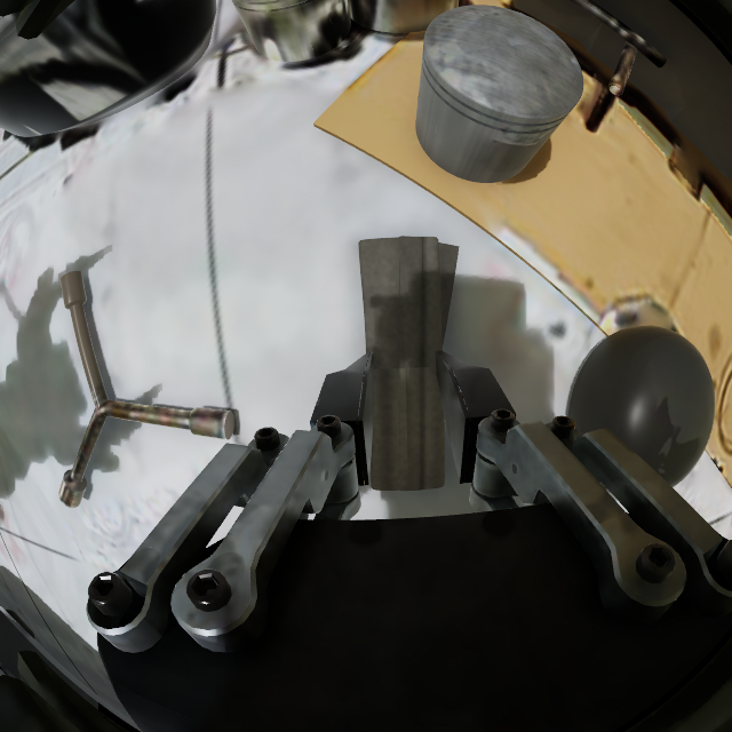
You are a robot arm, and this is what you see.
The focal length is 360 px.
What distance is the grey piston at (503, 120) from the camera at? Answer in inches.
3.3 in
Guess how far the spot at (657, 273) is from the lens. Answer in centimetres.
13.0 cm
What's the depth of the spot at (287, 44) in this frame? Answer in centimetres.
12.0 cm
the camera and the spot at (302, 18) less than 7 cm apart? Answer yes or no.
No
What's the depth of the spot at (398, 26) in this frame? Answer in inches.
4.8 in
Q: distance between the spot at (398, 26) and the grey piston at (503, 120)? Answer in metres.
0.105 m
